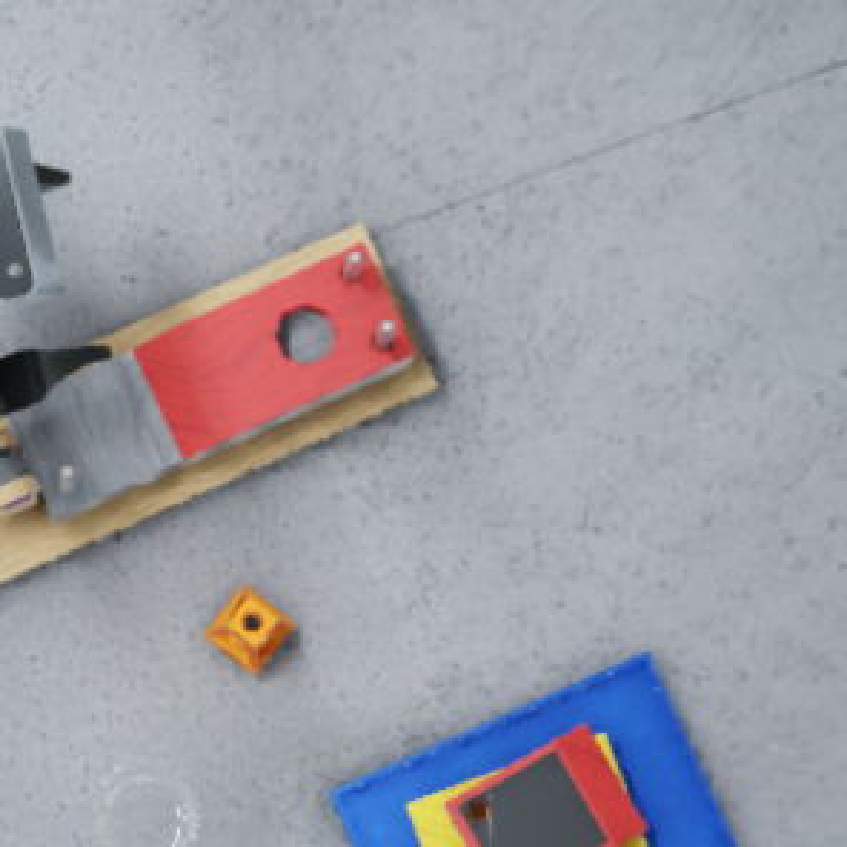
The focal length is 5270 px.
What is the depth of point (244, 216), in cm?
244.4
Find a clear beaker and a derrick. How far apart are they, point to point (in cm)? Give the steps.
Clear beaker: pixel (147, 834), depth ≈ 238.4 cm
Derrick: pixel (253, 648), depth ≈ 238.6 cm
Offset in the image plane ≈ 9.7 cm
Depth offset = 238.6 - 238.4 = 0.2 cm
Distance = √(offset in the image plane² + depth offset²) = √(9.7² + 0.2²) = 9.7 cm
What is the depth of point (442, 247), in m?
2.444
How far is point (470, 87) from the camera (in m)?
2.453
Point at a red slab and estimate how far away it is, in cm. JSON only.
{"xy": [547, 822], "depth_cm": 238.1}
